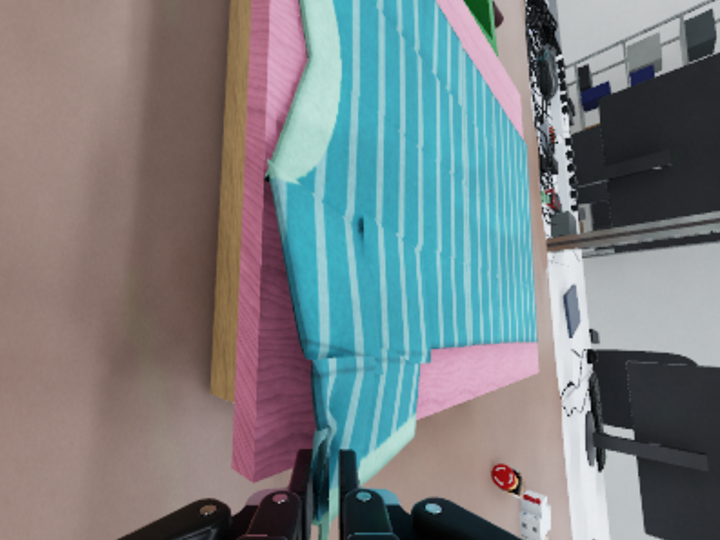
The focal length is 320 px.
(1) Let me know the depth of the white block at <537, 530>.
1. 0.071 m 2. 0.600 m 3. 0.294 m 4. 0.144 m
Solution: 2. 0.600 m
(2) Checking: how far is the surface at <497, 155> from my camera right now?
1. 1.129 m 2. 0.416 m 3. 0.685 m
Solution: 2. 0.416 m
(3) The surface at <404, 204>: more than 0.2 m from the lens or not?
1. No 2. Yes
Solution: 2. Yes
(4) Who's farther from the camera here, the surface at <119, 437> or the surface at <4, 448>?
1. the surface at <119, 437> 2. the surface at <4, 448>
Solution: 1. the surface at <119, 437>
